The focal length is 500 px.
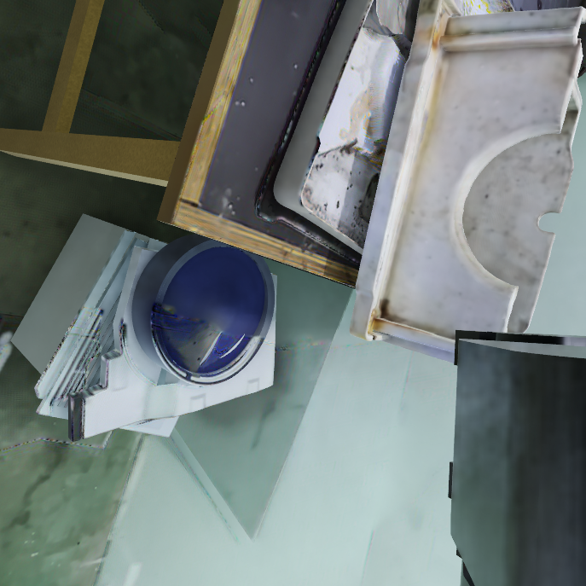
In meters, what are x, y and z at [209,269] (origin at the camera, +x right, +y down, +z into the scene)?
(-0.136, -0.037, 0.809)

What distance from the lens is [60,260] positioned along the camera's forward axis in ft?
3.46

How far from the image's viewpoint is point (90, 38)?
766mm

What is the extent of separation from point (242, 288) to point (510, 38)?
0.55m

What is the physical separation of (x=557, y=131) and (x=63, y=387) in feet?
2.55

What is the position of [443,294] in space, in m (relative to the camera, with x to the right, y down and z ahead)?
(0.150, 0.002, 0.495)

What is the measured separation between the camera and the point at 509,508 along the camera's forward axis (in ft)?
0.12

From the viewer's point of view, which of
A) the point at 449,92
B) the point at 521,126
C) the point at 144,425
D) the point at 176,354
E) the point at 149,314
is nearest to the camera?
the point at 521,126

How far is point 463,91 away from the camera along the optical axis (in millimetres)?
490

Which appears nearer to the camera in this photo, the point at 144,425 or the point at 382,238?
the point at 382,238

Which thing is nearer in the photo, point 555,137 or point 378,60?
point 378,60

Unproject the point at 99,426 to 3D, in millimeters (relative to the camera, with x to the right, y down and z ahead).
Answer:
(-314, 216, 800)

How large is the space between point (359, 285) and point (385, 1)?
251mm

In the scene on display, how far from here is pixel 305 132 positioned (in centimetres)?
41.9

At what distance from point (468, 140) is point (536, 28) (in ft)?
0.34

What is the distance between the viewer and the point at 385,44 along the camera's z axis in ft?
1.53

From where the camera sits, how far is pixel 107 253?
94.3 cm

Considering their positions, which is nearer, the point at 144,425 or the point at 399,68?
the point at 399,68

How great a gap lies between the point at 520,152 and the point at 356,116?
18.5cm

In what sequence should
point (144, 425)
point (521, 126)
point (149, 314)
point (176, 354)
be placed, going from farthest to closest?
point (144, 425), point (176, 354), point (149, 314), point (521, 126)

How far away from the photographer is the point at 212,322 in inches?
32.48

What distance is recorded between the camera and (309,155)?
408 millimetres

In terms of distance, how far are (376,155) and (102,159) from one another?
331mm
